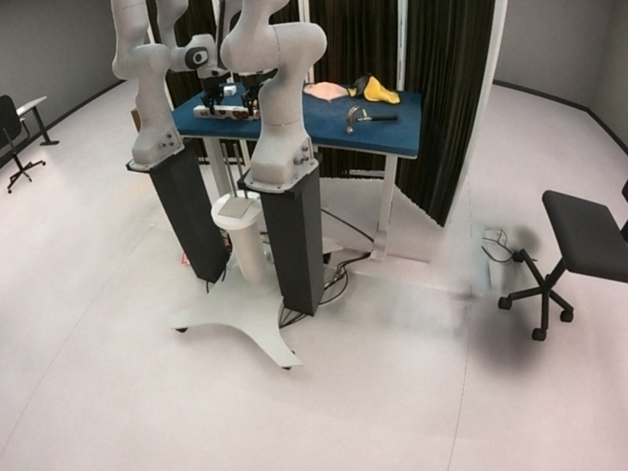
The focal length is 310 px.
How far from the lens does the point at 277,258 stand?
1109mm

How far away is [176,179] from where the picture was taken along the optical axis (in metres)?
1.03

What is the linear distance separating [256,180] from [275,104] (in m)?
0.20

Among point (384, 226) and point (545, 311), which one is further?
point (384, 226)

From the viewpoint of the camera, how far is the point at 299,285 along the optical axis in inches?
46.49

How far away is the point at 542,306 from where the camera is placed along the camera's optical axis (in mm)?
1127

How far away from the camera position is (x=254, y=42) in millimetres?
579

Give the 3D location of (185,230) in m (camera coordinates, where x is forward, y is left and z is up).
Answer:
(1.225, 0.541, 0.022)

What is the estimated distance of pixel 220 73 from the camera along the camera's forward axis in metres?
1.03

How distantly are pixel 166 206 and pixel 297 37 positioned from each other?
853mm

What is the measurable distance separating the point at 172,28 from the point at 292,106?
680mm

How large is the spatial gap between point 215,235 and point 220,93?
2.076 feet

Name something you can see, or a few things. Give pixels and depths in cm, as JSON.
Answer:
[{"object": "pink cloth", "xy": [331, 90], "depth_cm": 131.3}, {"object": "long white box", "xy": [235, 113], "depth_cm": 115.1}]

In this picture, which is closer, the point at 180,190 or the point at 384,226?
the point at 180,190

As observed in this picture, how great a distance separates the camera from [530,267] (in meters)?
1.29

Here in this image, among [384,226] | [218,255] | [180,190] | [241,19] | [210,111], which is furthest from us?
[384,226]

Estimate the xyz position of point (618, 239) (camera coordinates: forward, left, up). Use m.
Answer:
(0.821, -1.232, -0.015)

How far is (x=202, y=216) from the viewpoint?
1229mm
